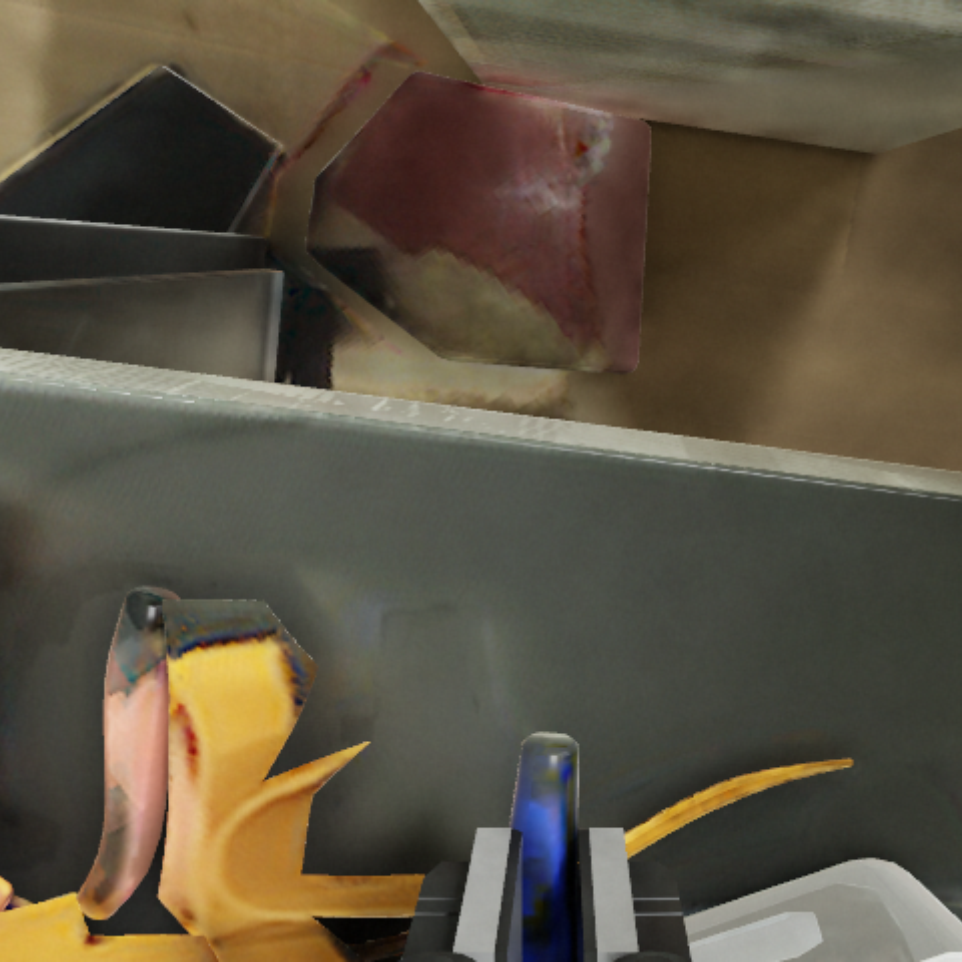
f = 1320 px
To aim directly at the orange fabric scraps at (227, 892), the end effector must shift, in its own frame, down.
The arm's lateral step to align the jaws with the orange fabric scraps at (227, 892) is 7.0 centimetres left.
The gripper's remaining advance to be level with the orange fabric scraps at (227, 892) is 8.2 centimetres.
